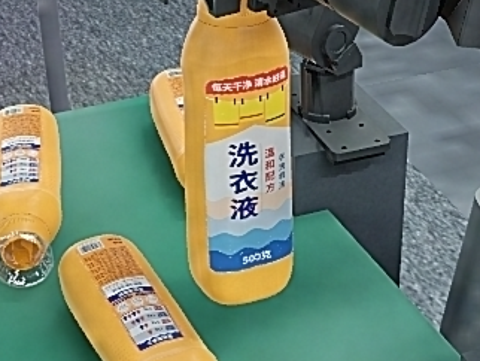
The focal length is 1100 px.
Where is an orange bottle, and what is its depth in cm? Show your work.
Location: (96, 296)
Opposite edges: (102, 359), (178, 306)
Apparent size = √((178 − 102)² + (359 − 306)²) = 93 px
Real size ≈ 8.5 cm
Distance = focal length × real size ÷ apparent size = 1100 × 8.5 ÷ 93 = 100.5 cm
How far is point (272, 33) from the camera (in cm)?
81.4
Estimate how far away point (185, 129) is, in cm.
85.7
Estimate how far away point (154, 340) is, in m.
0.962
